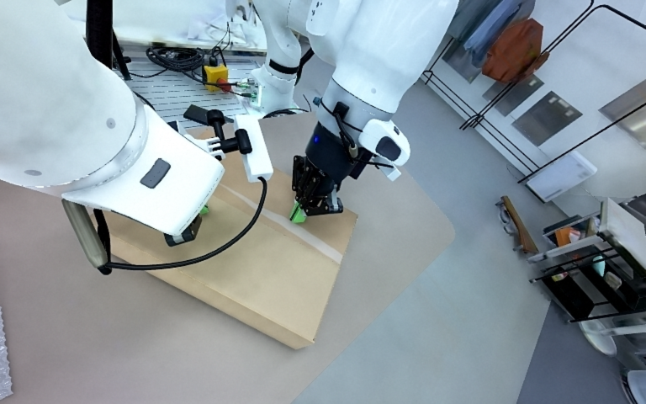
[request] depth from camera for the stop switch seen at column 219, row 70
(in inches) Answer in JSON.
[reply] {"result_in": 33.2}
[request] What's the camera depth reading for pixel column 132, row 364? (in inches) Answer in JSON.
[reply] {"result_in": 12.7}
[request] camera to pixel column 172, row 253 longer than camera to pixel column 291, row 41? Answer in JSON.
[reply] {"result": false}
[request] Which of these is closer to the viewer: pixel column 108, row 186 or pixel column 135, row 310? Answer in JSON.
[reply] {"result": "pixel column 108, row 186"}
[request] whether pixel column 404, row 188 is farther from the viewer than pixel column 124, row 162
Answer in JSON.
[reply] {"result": true}
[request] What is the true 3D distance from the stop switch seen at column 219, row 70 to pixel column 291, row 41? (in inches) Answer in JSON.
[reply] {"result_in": 11.5}
